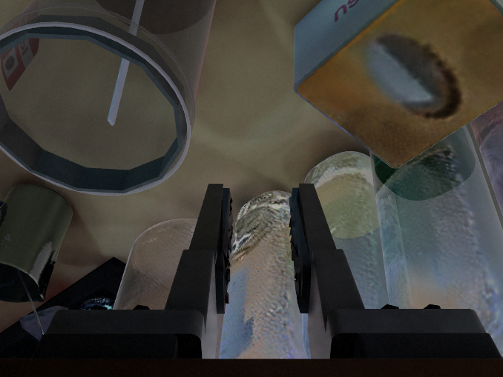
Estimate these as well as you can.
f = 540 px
How far left or right, up or down, and forward or back must the fingertips move to reach the tissue box seen at (317,27) (centimetres)? A rough figure will do. Answer in JSON. Use signs: + is right and down and forward.
Answer: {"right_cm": 4, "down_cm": 0, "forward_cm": 23}
Which way should I jog the tool to line it up with pixel (393,20), left or right? Answer in JSON.
Answer: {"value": "right"}
How far are the pincers' tips from the metal pitcher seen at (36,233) (centimetres)? A rough figure will do. Answer in JSON.
Answer: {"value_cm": 41}
If I want the jaws centered on pixel (393,20) vertically in the wrist view, how far up or down do I go (centimetres)? A rough figure will do. Answer in JSON. Use signs: + is down.
Answer: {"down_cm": -2}
The gripper must shift which way to line up with pixel (416,119), left or right? Answer in JSON.
Answer: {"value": "right"}
